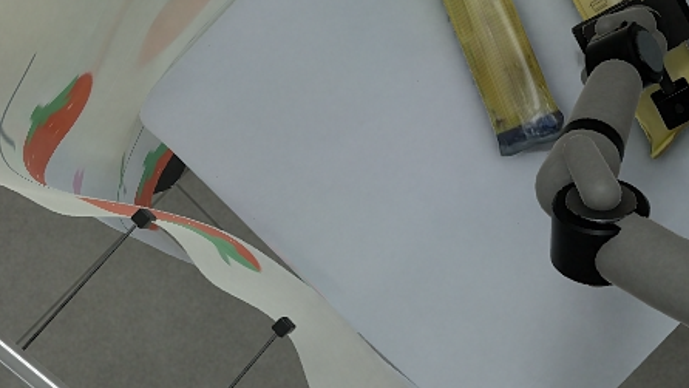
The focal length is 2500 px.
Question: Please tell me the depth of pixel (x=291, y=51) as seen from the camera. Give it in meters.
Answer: 2.79 metres.

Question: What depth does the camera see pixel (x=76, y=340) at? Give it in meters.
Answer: 3.58 metres.

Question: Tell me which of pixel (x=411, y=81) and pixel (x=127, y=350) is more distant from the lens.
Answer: Pixel (x=127, y=350).

